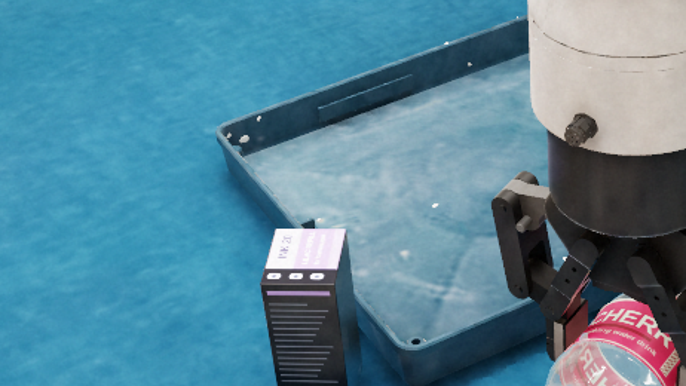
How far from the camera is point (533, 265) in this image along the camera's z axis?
28.67 inches

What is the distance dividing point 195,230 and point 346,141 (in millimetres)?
131

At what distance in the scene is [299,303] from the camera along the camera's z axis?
0.758 m

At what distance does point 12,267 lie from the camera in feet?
3.124

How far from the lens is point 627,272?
0.674 m

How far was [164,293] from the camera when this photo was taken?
3.002 ft

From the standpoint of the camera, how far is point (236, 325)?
2.895 feet

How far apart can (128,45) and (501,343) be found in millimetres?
477

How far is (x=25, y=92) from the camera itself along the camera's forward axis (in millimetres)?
1134

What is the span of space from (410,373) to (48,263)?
27.2 cm

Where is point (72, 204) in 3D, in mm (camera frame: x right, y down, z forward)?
(-185, 8, 1005)

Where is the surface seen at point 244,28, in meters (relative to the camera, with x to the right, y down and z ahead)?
(-0.079, -0.130, 1.182)

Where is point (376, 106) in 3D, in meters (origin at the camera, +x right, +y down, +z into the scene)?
(0.024, -0.061, 1.055)

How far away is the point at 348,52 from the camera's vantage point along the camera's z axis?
113.5cm

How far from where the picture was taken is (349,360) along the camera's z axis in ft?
2.605
